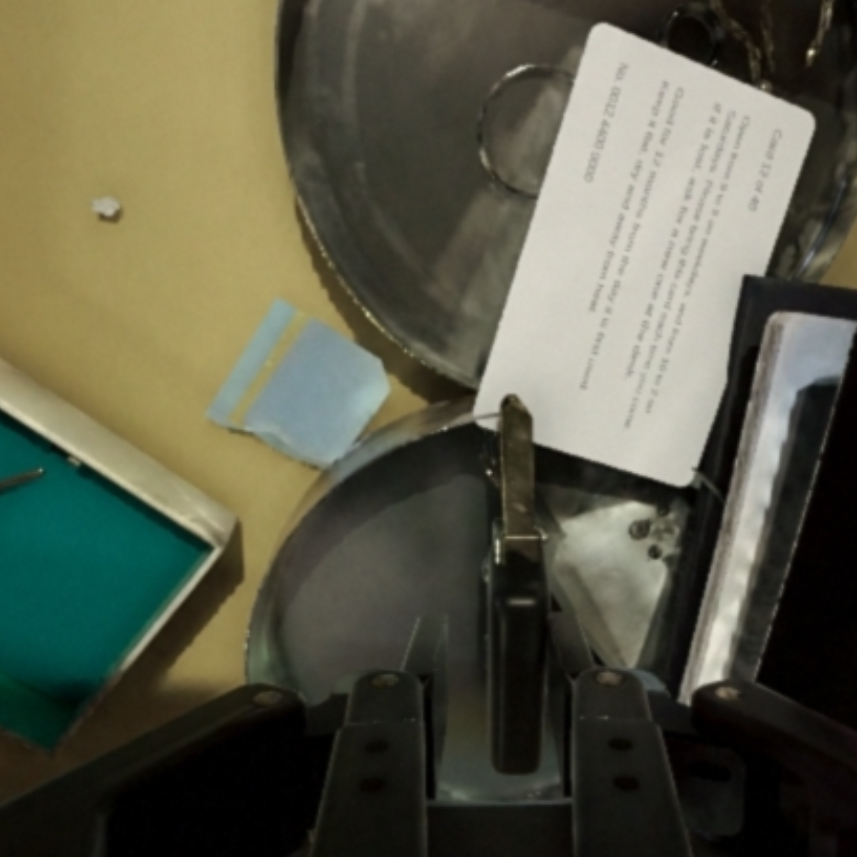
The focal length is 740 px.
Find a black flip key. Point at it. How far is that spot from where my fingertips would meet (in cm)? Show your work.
Where the fingertips would meet: at (496, 654), depth ≈ 16.9 cm
Black flip key: at (524, 642), depth ≈ 16.5 cm
Forward = object depth − fingertip depth = 16.5 − 16.9 = -0.4 cm
Right of the fingertips ≈ 0.6 cm
Down from the fingertips ≈ -0.4 cm
Total distance = √(forward² + right² + down²) = √((-0.4)² + 0.6² + (-0.4)²) = 0.8 cm
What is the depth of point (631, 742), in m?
0.094
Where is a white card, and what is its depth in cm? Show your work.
Position in the image: (671, 244)
Opposite edges: (577, 454), (706, 67)
Size in the image = √((706 − 577)² + (454 − 67)²) = 408 px
Real size ≈ 8.6 cm
Distance = focal length × real size ÷ size in the image = 740 × 8.6 ÷ 408 = 15.6 cm
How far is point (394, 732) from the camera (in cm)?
9.7
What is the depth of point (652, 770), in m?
0.087
